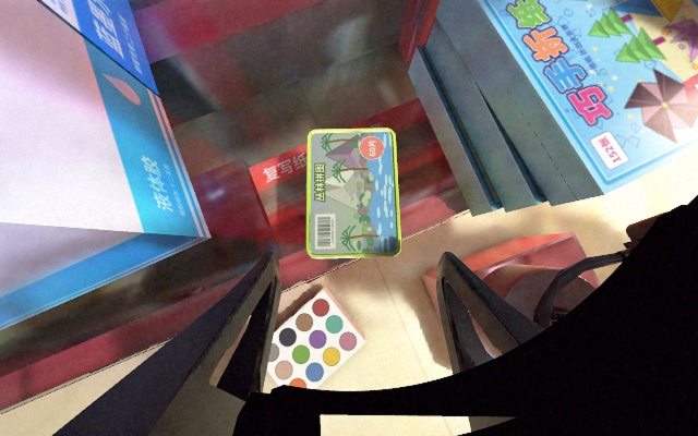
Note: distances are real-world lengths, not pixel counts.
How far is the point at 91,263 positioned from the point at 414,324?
33.2 centimetres

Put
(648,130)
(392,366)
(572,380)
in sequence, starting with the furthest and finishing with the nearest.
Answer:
1. (392,366)
2. (648,130)
3. (572,380)

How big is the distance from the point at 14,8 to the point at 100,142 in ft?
0.209

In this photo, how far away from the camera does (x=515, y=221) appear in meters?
0.339

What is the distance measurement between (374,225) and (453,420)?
1.080ft

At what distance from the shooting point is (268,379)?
0.308 metres

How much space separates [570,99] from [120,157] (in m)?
0.231

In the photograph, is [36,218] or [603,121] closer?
[36,218]

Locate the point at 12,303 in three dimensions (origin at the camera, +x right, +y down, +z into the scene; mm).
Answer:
(-193, 49, 127)

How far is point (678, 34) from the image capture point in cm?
10.7

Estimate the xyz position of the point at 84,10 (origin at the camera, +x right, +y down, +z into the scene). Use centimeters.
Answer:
(-17.2, -13.5, 14.5)

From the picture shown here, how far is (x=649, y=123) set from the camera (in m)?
0.100

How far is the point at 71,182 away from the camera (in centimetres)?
9.4

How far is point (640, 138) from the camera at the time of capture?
9.9 centimetres

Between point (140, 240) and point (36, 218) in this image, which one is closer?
point (36, 218)

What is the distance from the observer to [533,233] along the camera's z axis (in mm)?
336

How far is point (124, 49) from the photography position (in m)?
0.169
